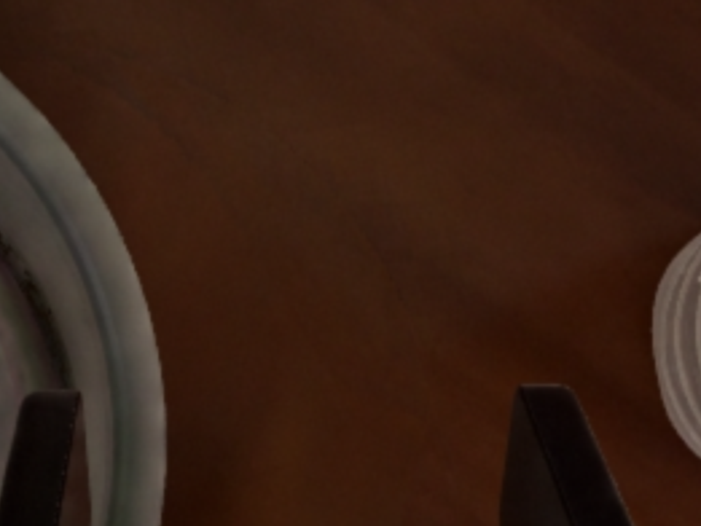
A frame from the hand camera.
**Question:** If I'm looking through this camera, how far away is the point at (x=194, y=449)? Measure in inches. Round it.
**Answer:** 12 inches

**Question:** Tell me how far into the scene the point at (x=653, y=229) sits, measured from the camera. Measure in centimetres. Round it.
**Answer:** 34 centimetres

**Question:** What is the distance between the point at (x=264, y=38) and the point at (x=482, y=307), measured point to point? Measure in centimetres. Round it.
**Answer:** 7 centimetres

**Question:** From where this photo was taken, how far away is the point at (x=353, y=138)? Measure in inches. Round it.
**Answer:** 13 inches

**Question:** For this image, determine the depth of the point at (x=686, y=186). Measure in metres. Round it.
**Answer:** 0.34 metres

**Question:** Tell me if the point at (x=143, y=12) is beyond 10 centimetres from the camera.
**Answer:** Yes

